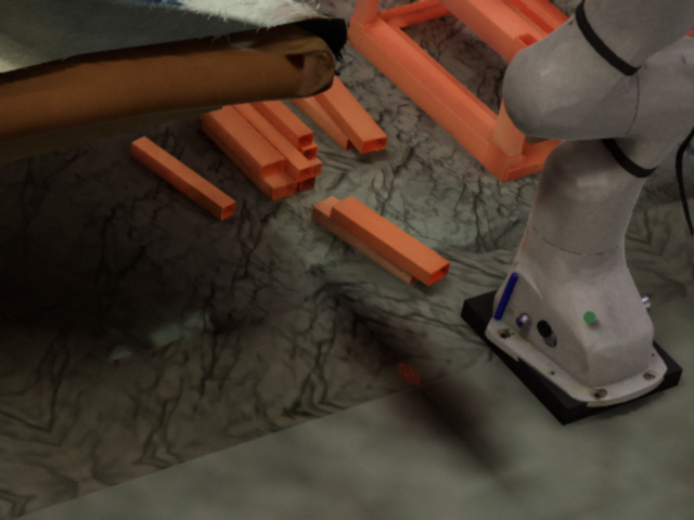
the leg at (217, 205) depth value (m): 3.10
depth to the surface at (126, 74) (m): 2.65
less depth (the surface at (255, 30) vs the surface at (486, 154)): surface at (255, 30)
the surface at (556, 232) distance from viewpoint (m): 2.90
